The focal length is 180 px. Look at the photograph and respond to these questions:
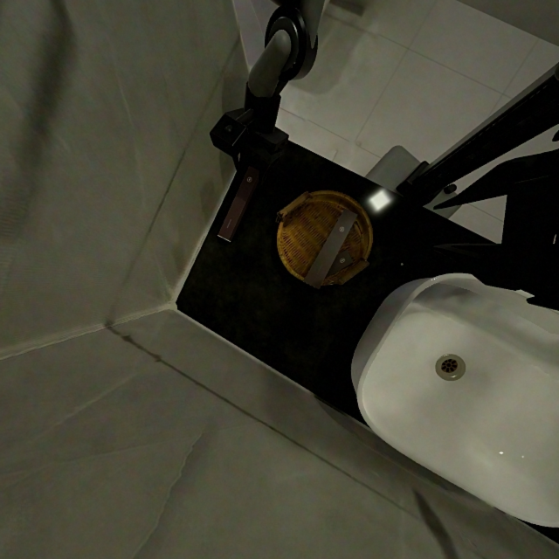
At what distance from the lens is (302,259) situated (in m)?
0.428

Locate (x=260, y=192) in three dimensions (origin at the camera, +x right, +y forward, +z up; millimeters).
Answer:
(-47, 436, 216)

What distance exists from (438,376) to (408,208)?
0.391 meters

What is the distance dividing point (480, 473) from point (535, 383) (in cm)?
22.4

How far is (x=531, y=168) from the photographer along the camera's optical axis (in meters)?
0.113

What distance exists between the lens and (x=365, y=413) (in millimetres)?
312

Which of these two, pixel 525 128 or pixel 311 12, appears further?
pixel 525 128

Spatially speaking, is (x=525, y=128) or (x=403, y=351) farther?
(x=525, y=128)

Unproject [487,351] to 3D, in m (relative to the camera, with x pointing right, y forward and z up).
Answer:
(0.460, 0.386, -0.159)

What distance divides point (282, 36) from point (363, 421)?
2.350 ft

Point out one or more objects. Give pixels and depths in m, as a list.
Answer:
- long dark brown box (227,232): 0.429 m

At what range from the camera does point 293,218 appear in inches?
16.71

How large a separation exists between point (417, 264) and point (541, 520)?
0.474m

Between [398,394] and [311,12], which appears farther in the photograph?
[398,394]

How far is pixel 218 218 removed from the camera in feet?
1.474

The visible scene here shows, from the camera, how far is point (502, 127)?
479 mm

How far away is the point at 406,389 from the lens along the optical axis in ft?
1.330

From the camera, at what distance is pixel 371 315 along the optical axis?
0.427 metres
